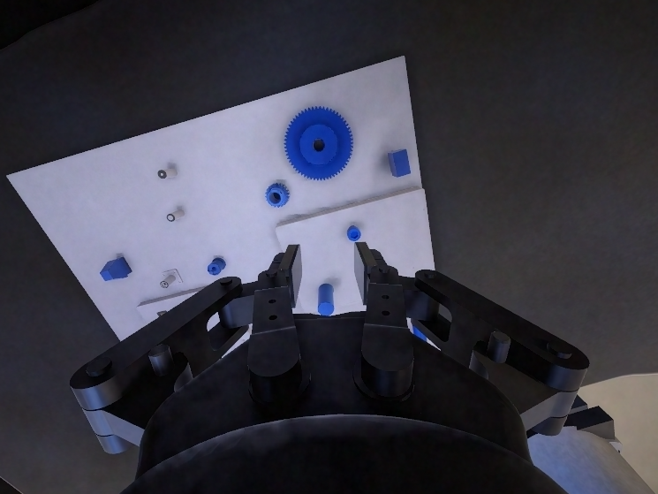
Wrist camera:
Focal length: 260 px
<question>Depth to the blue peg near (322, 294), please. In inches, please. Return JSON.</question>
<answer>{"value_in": 10.1}</answer>
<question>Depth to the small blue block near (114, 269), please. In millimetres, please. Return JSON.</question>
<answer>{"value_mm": 259}</answer>
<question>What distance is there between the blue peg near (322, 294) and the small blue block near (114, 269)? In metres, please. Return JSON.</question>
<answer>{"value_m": 0.212}</answer>
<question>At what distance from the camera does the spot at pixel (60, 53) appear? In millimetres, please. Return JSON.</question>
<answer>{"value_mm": 210}</answer>
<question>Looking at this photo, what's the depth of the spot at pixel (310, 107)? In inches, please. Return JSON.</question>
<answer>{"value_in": 8.9}</answer>
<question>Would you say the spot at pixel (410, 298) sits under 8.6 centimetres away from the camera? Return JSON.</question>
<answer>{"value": false}</answer>
